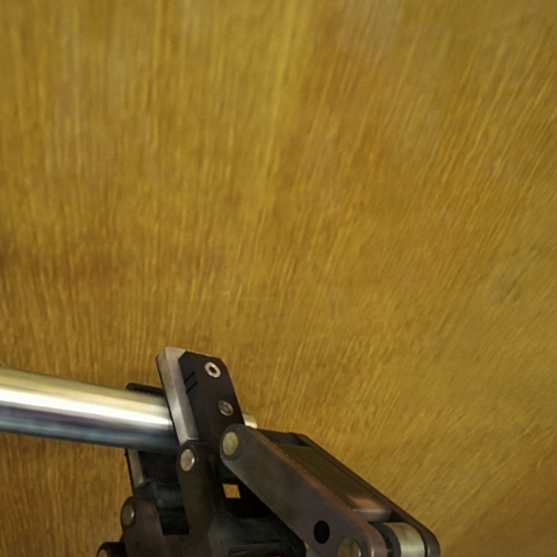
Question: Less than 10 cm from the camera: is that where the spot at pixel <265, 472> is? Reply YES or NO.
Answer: NO

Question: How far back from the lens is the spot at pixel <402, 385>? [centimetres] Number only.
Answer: 32.5

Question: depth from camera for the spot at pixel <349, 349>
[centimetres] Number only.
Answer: 29.1

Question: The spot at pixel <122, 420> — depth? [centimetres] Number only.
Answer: 19.2

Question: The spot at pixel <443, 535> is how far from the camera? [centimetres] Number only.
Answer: 52.9

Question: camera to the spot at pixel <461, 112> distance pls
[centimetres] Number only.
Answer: 20.1

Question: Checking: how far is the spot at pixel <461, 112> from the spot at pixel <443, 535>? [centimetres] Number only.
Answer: 43.0

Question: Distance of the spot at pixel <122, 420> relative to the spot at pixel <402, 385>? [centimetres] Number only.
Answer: 17.3

